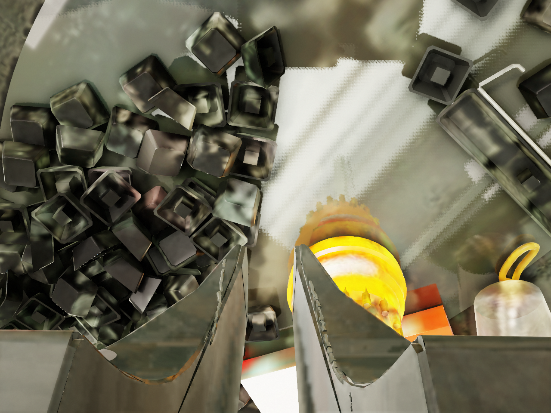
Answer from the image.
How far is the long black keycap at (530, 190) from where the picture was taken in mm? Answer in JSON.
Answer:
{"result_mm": 237}
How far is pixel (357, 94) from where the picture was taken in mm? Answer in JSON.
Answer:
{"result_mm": 229}
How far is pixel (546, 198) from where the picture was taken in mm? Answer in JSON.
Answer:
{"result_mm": 247}
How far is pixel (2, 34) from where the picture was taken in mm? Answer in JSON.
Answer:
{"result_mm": 222}
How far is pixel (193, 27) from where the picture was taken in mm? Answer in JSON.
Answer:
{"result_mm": 219}
